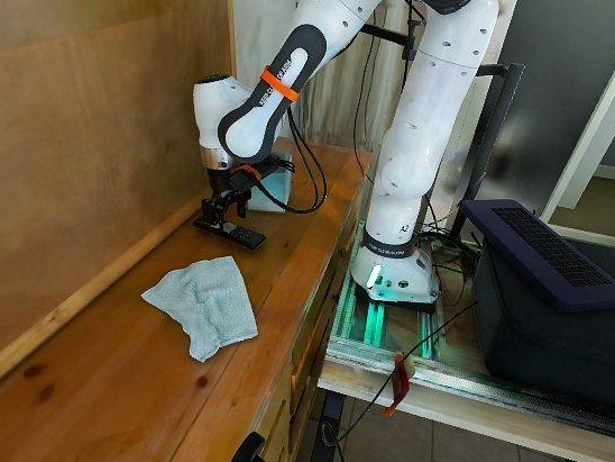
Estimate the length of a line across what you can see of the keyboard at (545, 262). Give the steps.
True span ≈ 37.3 cm
Opposite edges: (468, 200), (602, 308)
Span in the image = √((602 - 468)² + (308 - 200)²) = 172 px
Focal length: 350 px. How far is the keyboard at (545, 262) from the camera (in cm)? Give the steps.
Depth = focal length · true span / span in the image = 350 · 37.3 / 172 = 75.9 cm
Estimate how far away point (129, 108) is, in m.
0.66
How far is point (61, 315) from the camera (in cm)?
61.7
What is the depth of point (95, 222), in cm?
64.3
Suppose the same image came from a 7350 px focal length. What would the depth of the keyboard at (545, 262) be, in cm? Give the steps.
Depth = focal length · true span / span in the image = 7350 · 37.3 / 172 = 1593.9 cm
